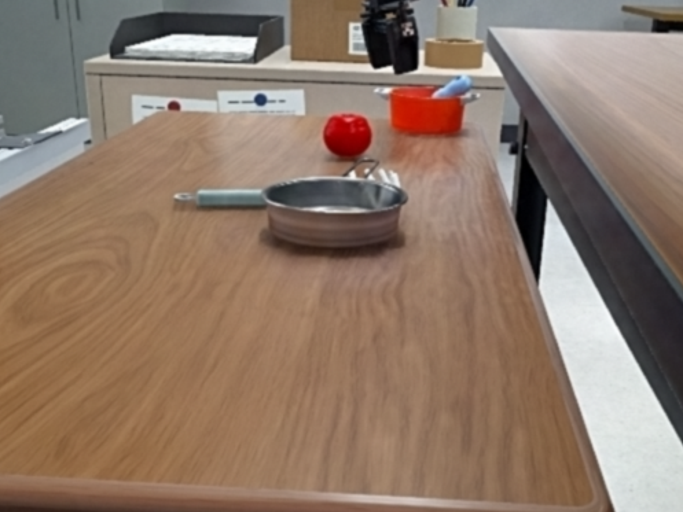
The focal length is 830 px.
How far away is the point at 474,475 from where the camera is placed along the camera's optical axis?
295 millimetres

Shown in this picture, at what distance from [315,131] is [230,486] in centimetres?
64.9

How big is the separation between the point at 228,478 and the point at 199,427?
1.48 inches

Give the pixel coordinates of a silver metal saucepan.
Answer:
(344,225)

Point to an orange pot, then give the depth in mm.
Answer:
[421,115], 884 mm

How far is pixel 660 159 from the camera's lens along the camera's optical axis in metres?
0.36

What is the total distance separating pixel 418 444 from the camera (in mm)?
315

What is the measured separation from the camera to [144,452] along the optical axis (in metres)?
0.31

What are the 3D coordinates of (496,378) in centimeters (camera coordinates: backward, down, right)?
(-36.6, 5.5, 7.0)

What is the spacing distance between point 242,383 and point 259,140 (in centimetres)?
51.8

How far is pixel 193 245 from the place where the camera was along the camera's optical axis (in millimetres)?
535

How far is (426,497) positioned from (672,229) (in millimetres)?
122

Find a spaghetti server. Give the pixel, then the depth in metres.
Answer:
(208, 201), 0.611 metres

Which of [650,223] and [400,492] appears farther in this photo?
[400,492]

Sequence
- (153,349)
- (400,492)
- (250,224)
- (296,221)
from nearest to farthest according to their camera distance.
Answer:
(400,492) < (153,349) < (296,221) < (250,224)

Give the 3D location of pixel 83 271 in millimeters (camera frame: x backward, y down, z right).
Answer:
(-488, 9, -150)

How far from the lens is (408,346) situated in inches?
15.60

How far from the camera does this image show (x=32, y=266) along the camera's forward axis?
49.4cm

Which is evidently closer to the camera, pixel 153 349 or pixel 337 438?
pixel 337 438

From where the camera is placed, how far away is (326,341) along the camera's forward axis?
1.317 ft
